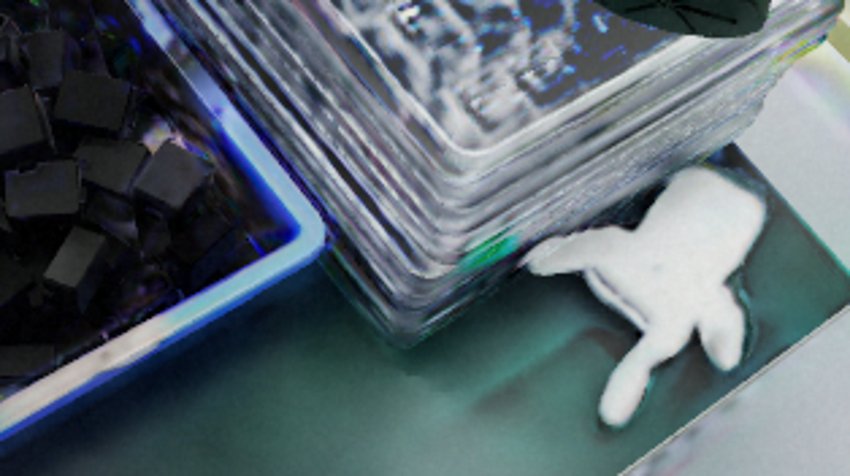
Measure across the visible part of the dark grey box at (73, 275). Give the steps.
Real size ≈ 5.0 cm
Edge pixels: (55, 308), (97, 235)
Size in pixels = √((97 − 55)² + (308 − 235)²) = 84 px
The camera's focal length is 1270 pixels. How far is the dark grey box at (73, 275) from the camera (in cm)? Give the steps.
Distance = focal length × real size ÷ size in pixels = 1270 × 5.0 ÷ 84 = 75.6 cm
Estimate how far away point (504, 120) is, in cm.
68.4
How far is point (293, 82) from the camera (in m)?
0.762
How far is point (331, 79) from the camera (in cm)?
73.3
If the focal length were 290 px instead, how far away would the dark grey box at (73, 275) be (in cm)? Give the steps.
Distance = focal length × real size ÷ size in pixels = 290 × 5.0 ÷ 84 = 17.3 cm
